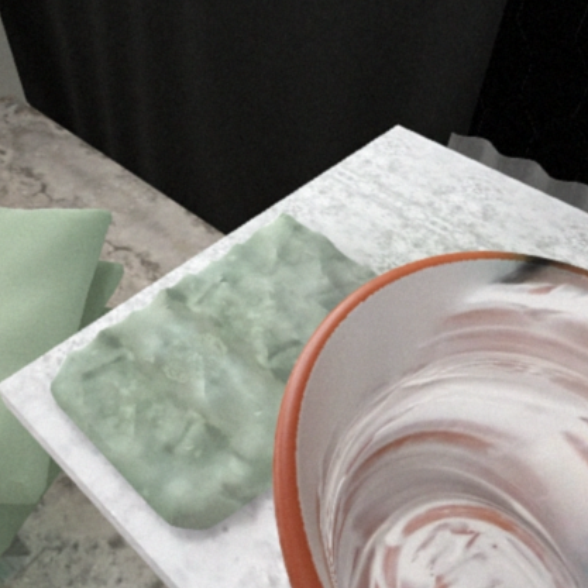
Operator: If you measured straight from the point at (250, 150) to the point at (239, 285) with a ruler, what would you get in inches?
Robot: 45.3
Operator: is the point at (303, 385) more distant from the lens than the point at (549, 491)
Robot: No.
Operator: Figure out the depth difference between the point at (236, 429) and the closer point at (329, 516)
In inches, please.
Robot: 4.7
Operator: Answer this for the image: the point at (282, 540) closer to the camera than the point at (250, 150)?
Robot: Yes.
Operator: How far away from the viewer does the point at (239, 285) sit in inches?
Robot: 22.8
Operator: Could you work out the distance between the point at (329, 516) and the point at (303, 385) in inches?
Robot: 4.3
